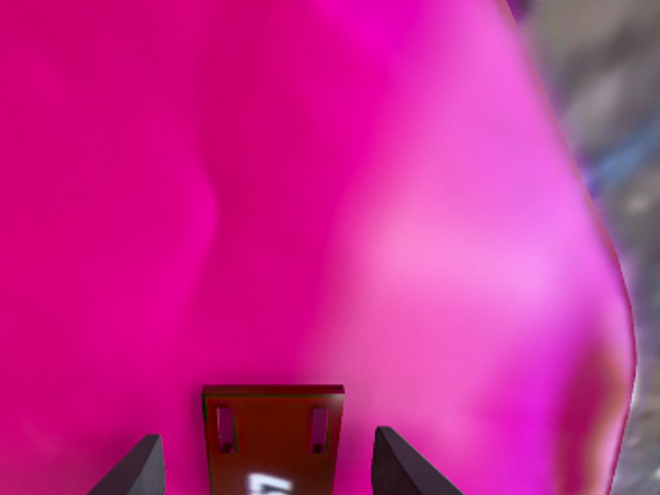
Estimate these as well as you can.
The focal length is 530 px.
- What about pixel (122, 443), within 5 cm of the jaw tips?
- yes
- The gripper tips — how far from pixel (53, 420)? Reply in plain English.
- It's 4.7 cm.
